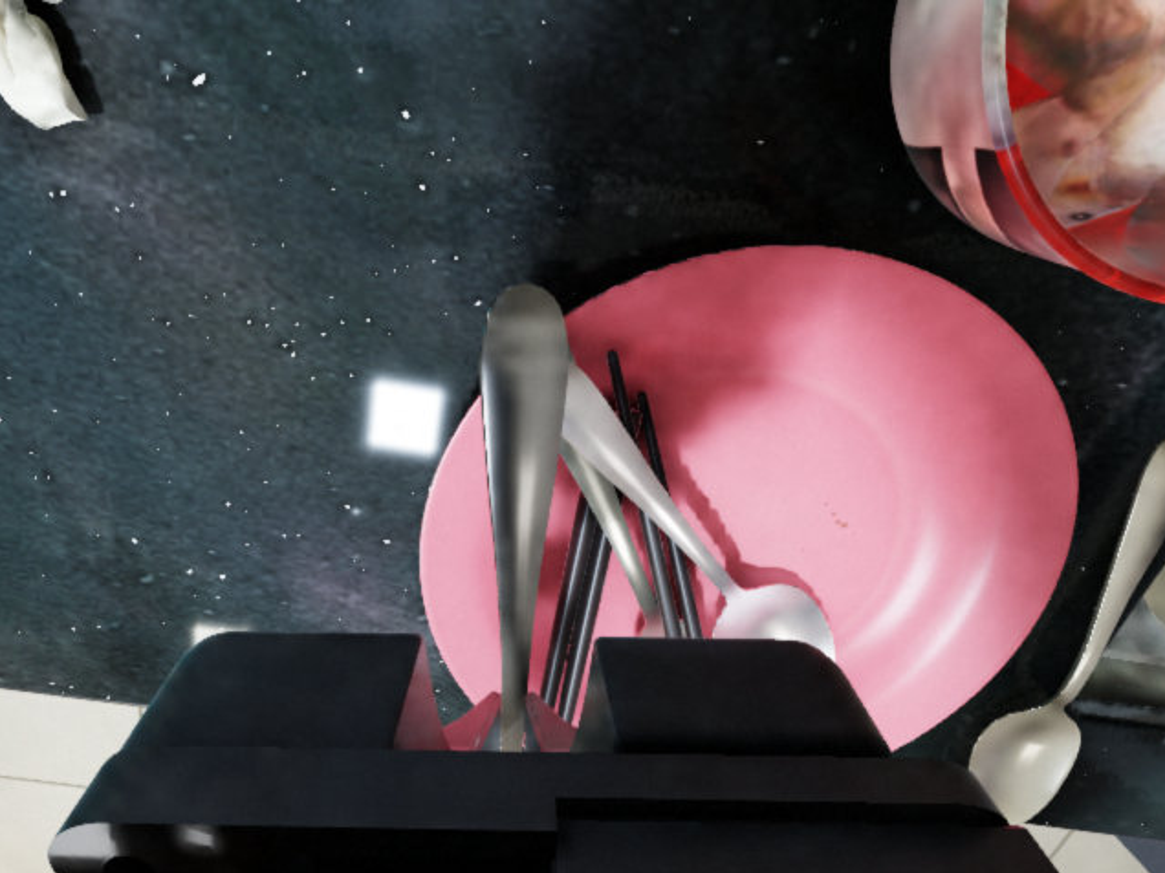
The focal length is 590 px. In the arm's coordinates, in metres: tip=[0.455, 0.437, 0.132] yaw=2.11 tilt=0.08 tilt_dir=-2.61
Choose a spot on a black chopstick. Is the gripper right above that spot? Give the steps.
Black chopstick: pixel (598, 571)
Where the gripper would land: (514, 547)
Gap right in the picture ≈ 0.029 m
Gap up in the picture ≈ -0.001 m
Picture right, in the arm's axes = (cos(yaw), sin(yaw)) = (cos(2.11), sin(2.11)) = (-0.513, 0.858)
Picture up, in the arm's axes = (-sin(yaw), cos(yaw)) = (-0.858, -0.513)
Move = gap right × picture right + gap up × picture up = 0.029 × (-0.513, 0.858) + (-0.001) × (-0.858, -0.513) = (-0.014, 0.025) m
New position = tip + move = (0.455, 0.437) + (-0.014, 0.025) = (0.441, 0.462) m
Length of the move = √((-0.014)² + 0.025²) = 0.029 m
Lined up (within 0.02 m)? 0.029 ≥ 0.02, so no
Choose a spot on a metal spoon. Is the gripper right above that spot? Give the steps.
Metal spoon: pixel (594, 440)
Where the gripper would land: (514, 547)
Gap right in the picture ≈ 0.024 m
Gap up in the picture ≈ 0.054 m
Picture right, in the arm's axes = (cos(yaw), sin(yaw)) = (cos(2.11), sin(2.11)) = (-0.513, 0.858)
Picture up, in the arm's axes = (-sin(yaw), cos(yaw)) = (-0.858, -0.513)
Move = gap right × picture right + gap up × picture up = 0.024 × (-0.513, 0.858) + 0.054 × (-0.858, -0.513) = (-0.059, -0.007) m
New position = tip + move = (0.455, 0.437) + (-0.059, -0.007) = (0.396, 0.430) m
Length of the move = √((-0.059)² + (-0.007)²) = 0.059 m
Lined up (within 0.02 m)? 0.059 ≥ 0.02, so no
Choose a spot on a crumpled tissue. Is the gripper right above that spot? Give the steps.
Crumpled tissue: pixel (26, 55)
Where the gripper would land: (514, 547)
Gap right in the picture ≈ -0.132 m
Gap up in the picture ≈ 0.156 m
Picture right, in the arm's axes = (cos(yaw), sin(yaw)) = (cos(2.11), sin(2.11)) = (-0.513, 0.858)
Picture up, in the arm's axes = (-sin(yaw), cos(yaw)) = (-0.858, -0.513)
Move = gap right × picture right + gap up × picture up = -0.132 × (-0.513, 0.858) + 0.156 × (-0.858, -0.513) = (-0.066, -0.193) m
New position = tip + move = (0.455, 0.437) + (-0.066, -0.193) = (0.389, 0.244) m
Length of the move = √((-0.066)² + (-0.193)²) = 0.204 m
Lined up (within 0.02 m)? 0.204 ≥ 0.02, so no
